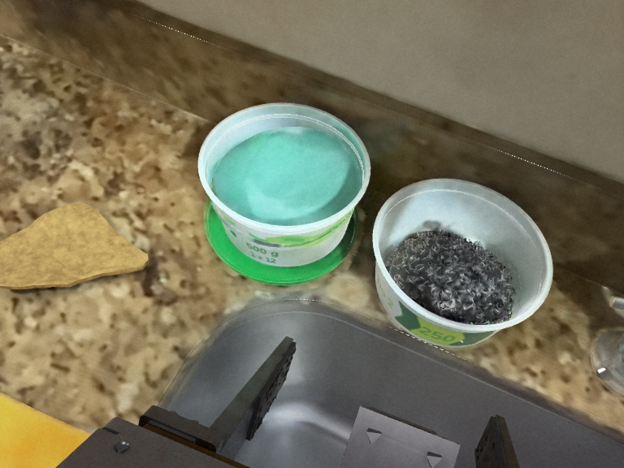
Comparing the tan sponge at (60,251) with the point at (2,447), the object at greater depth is the tan sponge at (60,251).
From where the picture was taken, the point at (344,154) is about 36.7 cm away.
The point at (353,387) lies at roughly 45.6 cm from the camera.
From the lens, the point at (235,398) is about 19.2 cm away.
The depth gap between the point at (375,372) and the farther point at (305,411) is 12.7 cm.
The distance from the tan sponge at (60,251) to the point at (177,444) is 25.7 cm.
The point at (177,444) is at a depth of 14.8 cm.
